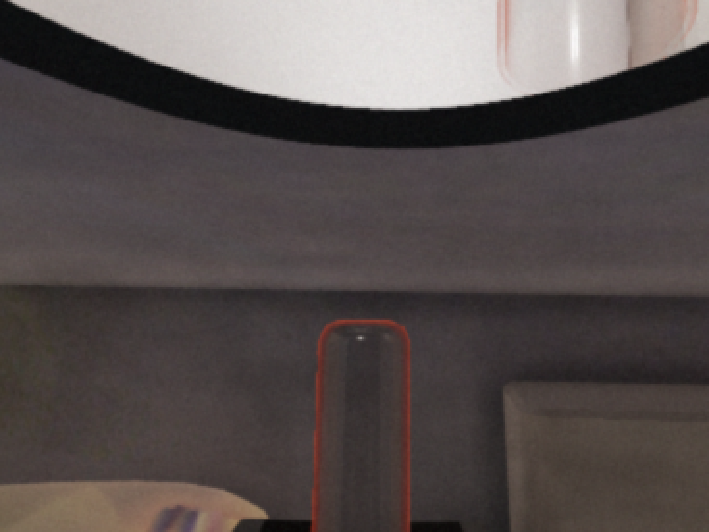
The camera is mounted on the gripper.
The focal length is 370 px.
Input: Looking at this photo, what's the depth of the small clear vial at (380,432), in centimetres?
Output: 6.0 centimetres
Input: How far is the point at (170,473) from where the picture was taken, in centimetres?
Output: 10.8 centimetres
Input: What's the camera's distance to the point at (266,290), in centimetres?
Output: 10.8 centimetres
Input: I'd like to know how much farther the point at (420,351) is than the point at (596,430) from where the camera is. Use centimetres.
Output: 3.8 centimetres
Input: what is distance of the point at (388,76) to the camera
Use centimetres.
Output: 7.9 centimetres
